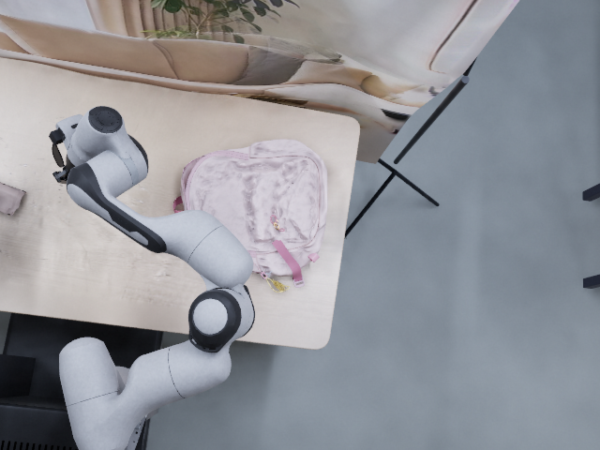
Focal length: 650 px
how far apart pixel (307, 271) and pixel (241, 182)
Use feet. Format: JSON Answer: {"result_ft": 1}
Find the distance between the pink school bag near (287, 175) and the camera. Use feet. Format: JSON Answer: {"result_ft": 6}
Does pixel (307, 271) sit beyond the 10 ft mark from the camera? Format: JSON Answer: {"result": false}
Need depth of pixel (31, 272) from the camera. Use feet. Format: JSON Answer: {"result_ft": 6}
Estimate how far the pink school bag near (287, 175) lies from pixel (292, 285) in the physical scene. Use feet. Format: JSON Answer: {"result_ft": 1}
How far is pixel (292, 285) from where the picture was taken, in feet? Format: JSON Answer: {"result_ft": 6}
Could you estimate how far pixel (139, 433) is from the camera, in feet? Format: JSON Answer: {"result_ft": 5}
